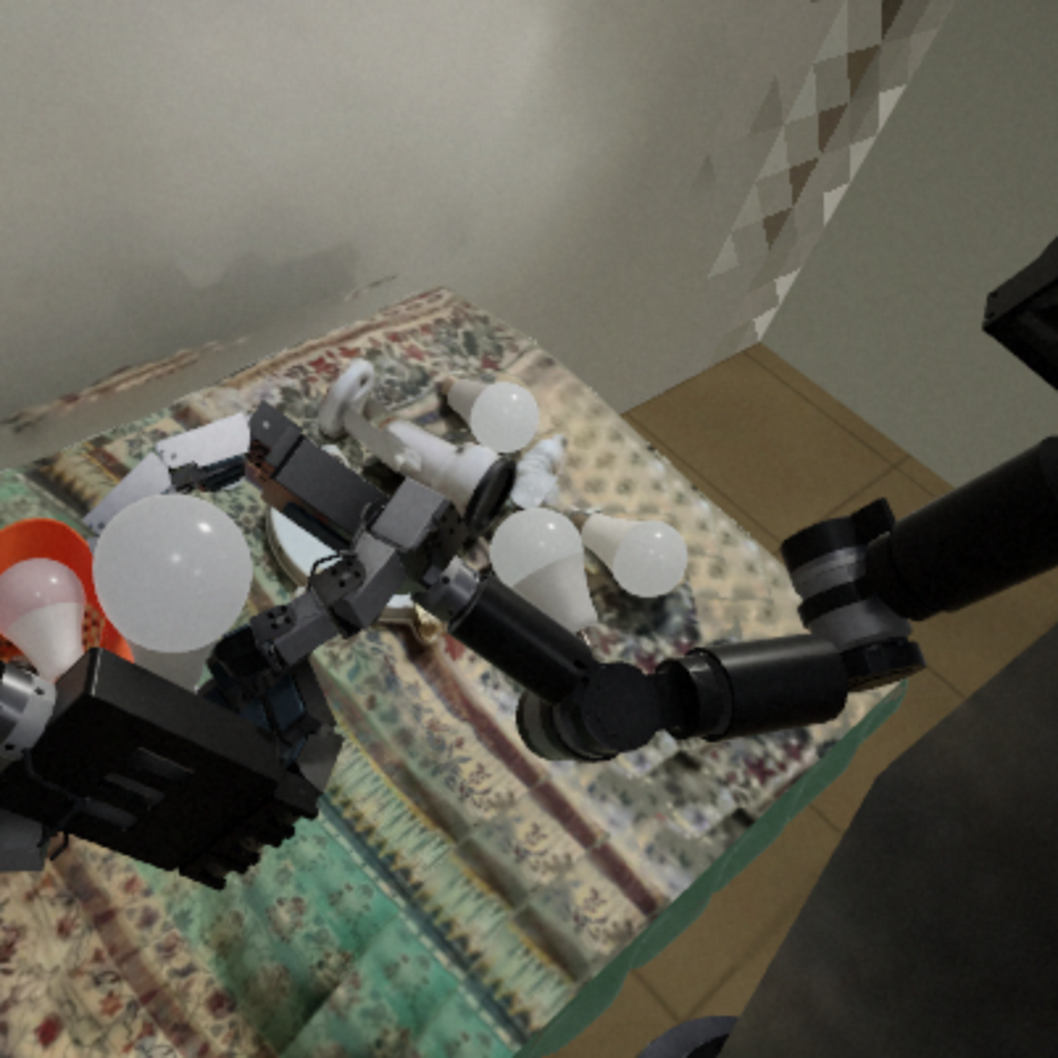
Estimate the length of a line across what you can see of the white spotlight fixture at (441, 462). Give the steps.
True span ≈ 25.0 cm
Edge pixels: (331, 384), (502, 506)
Span in the image = sqrt((502 - 331)^2 + (506 - 384)^2) = 210 px
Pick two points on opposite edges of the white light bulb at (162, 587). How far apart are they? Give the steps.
True span ≈ 9.7 cm
Edge pixels: (131, 651), (205, 502)
Span in the image = sqrt((205 - 131)^2 + (651 - 502)^2) = 166 px
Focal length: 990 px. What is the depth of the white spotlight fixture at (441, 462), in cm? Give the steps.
Depth = focal length * true span / span in the image = 990 * 25.0 / 210 = 117.9 cm
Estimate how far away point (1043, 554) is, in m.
0.674
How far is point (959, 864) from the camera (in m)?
0.321
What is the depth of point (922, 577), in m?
0.736
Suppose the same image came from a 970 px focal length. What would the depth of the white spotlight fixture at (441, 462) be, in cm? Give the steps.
Depth = focal length * true span / span in the image = 970 * 25.0 / 210 = 115.5 cm
